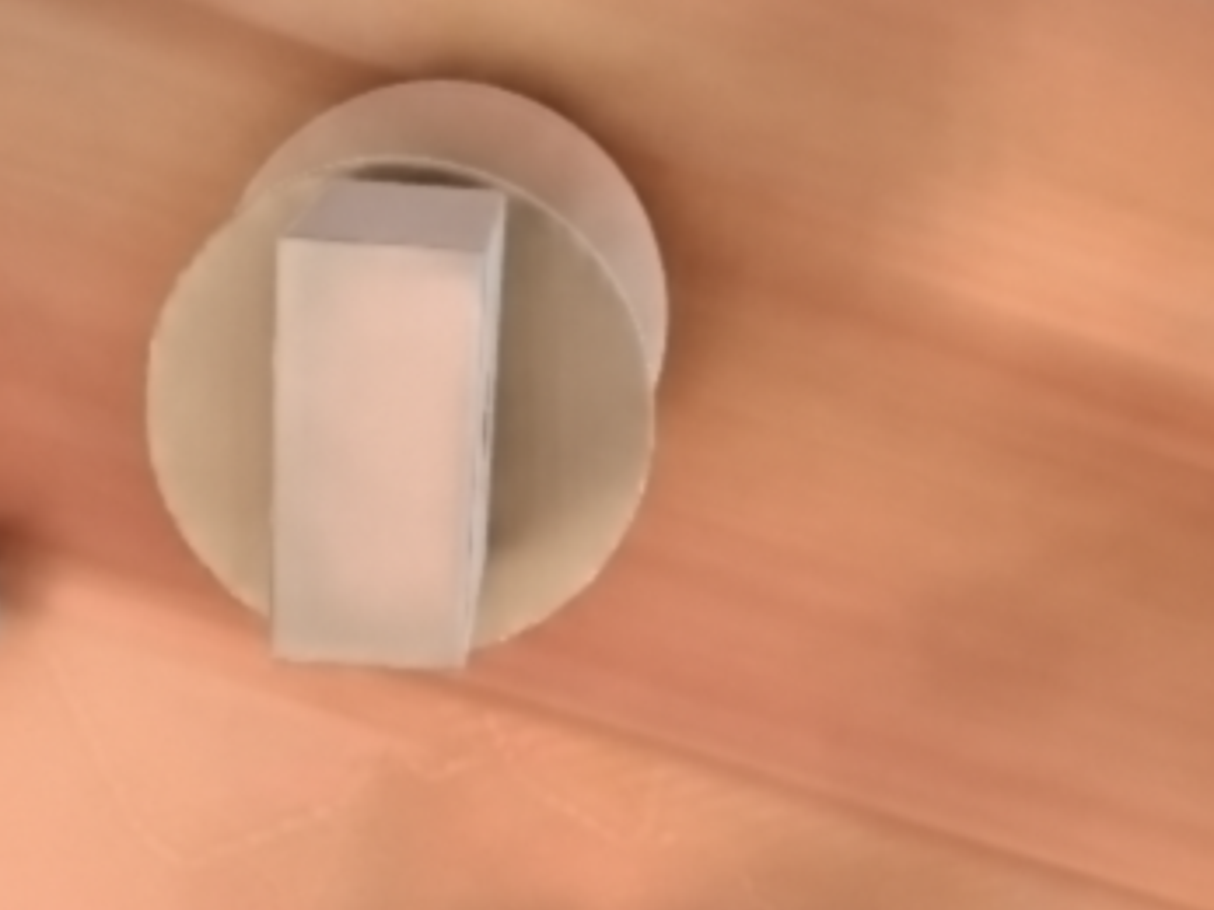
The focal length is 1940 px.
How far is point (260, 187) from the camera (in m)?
0.183
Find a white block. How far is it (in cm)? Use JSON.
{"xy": [355, 561], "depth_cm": 13.0}
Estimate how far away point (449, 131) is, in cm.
17.7
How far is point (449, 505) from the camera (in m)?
0.129
